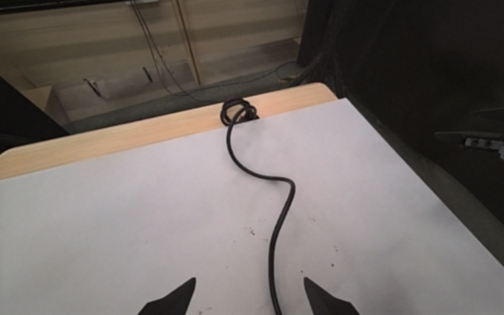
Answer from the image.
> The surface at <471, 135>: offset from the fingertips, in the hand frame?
Right: 275 mm, then up: 114 mm, then forward: 93 mm
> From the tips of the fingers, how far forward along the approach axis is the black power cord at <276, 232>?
Roughly 98 mm
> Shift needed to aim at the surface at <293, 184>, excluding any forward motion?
Right: 61 mm, then up: 50 mm
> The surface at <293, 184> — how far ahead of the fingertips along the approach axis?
Roughly 135 mm
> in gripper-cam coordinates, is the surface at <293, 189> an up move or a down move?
Up
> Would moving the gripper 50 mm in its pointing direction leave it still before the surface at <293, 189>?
Yes
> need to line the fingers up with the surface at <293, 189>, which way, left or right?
Right
